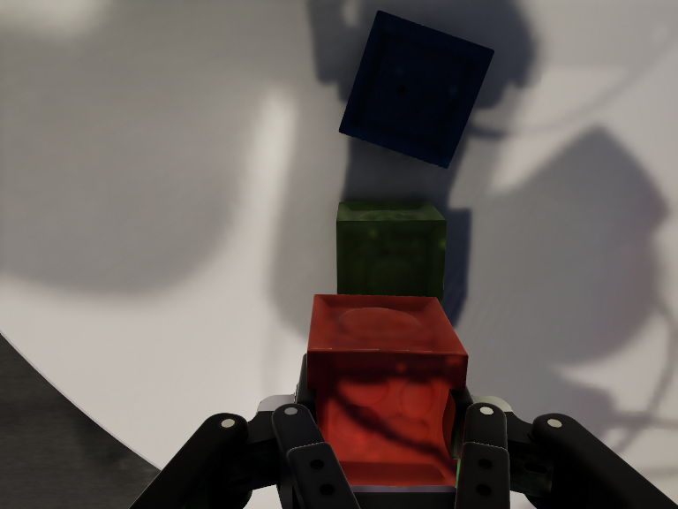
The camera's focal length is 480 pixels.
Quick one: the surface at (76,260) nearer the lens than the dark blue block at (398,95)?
No
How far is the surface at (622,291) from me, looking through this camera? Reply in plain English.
29.8 centimetres or so.
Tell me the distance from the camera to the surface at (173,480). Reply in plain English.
12.1 centimetres, roughly.
